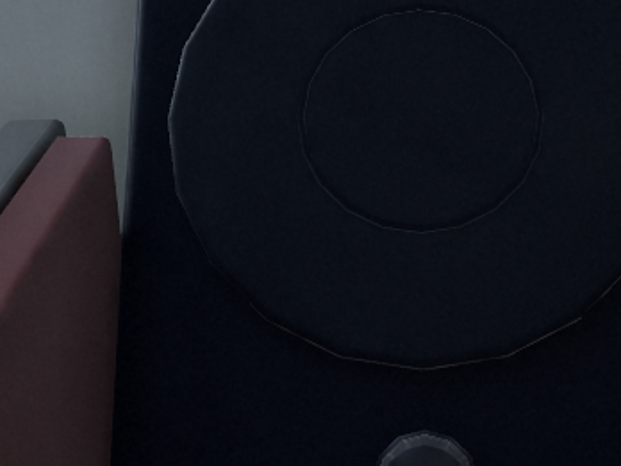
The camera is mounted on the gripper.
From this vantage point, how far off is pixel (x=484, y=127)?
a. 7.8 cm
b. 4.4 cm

a

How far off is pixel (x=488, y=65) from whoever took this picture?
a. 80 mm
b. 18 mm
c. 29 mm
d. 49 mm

a

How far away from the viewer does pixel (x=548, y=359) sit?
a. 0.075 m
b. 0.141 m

a

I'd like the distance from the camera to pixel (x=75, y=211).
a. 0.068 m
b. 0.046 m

a

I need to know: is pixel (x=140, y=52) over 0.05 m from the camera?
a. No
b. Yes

b

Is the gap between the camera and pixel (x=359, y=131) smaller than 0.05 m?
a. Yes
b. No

b

